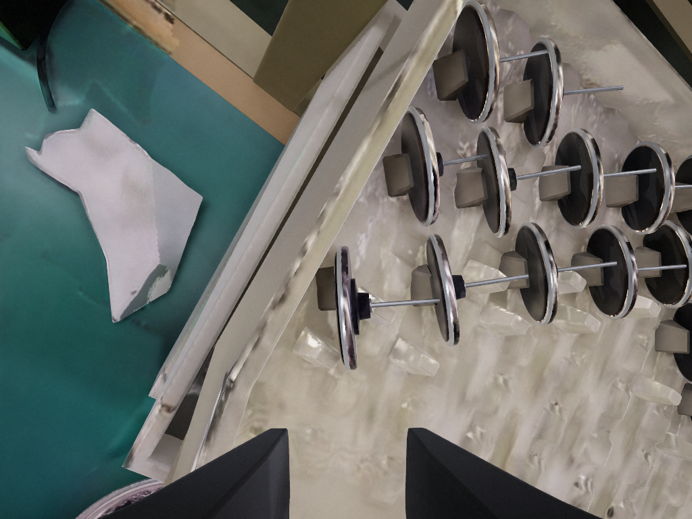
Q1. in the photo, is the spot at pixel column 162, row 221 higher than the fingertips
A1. Yes.

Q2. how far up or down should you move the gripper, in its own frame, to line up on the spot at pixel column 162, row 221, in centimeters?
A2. Shift 1.9 centimeters up.

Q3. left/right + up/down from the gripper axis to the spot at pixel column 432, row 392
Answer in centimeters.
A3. Move the gripper 3.3 centimeters right and 3.6 centimeters down.

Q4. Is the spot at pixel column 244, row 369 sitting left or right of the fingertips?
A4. It's left for the spot at pixel column 244, row 369.

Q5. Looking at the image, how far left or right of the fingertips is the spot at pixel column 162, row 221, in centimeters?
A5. Maybe 11.8 centimeters left.

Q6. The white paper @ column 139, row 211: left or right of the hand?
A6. For the white paper @ column 139, row 211, it's left.

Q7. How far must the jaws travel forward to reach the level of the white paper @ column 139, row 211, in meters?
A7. Estimated 0.214 meters.

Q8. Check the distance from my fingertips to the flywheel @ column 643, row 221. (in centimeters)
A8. 17.8 centimeters in a straight line.

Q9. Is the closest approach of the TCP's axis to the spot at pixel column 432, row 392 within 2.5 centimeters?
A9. no

